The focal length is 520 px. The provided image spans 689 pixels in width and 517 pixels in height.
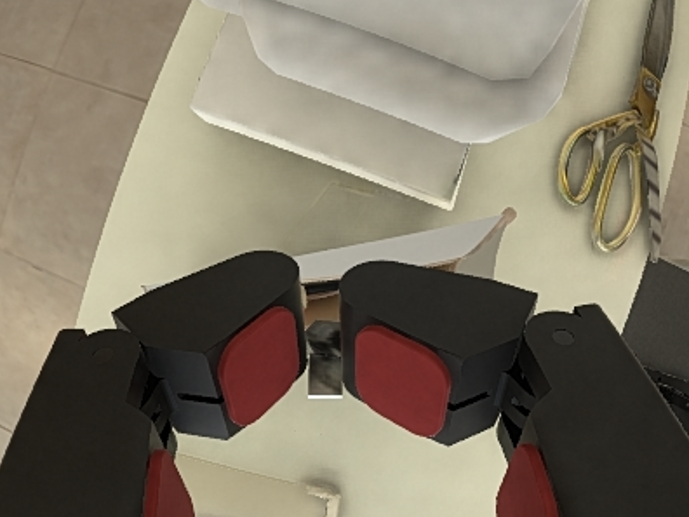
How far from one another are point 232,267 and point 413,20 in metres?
0.09

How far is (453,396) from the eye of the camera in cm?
13.1

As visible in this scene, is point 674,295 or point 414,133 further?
point 674,295

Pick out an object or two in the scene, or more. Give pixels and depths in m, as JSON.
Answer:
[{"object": "gold handled scissors", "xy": [656, 32], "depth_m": 0.341}]

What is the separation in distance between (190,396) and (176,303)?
27 millimetres

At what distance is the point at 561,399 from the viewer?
108 mm

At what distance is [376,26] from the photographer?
12.9 cm

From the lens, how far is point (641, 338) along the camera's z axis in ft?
2.43

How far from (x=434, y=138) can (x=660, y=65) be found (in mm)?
231

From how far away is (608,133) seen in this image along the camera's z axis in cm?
33.5

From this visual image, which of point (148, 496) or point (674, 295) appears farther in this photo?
point (674, 295)

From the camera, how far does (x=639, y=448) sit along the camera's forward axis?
0.09 meters

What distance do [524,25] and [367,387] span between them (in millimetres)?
106

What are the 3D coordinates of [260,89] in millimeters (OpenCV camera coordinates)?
(-46, -92, 269)

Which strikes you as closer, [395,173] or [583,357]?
[583,357]

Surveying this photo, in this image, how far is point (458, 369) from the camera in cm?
12.5

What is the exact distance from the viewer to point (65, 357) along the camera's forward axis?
0.396ft

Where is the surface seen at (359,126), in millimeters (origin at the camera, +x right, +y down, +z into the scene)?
(8, -71, 273)
